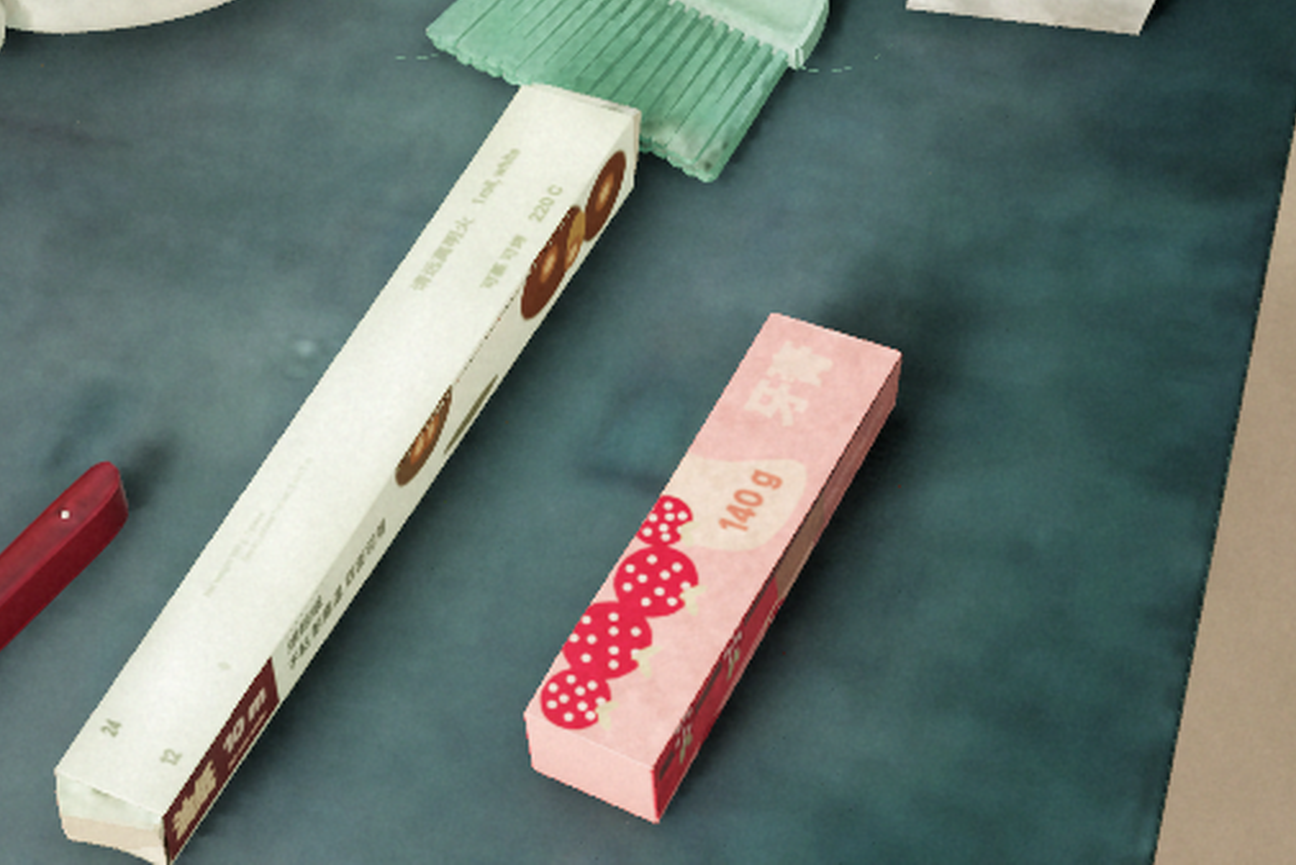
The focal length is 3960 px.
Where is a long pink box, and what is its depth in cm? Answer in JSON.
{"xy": [817, 414], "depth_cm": 131.9}
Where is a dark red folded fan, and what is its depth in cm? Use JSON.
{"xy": [8, 601], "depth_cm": 130.2}
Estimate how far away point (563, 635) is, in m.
1.309
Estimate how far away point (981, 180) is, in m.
1.416
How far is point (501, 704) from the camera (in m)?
1.294
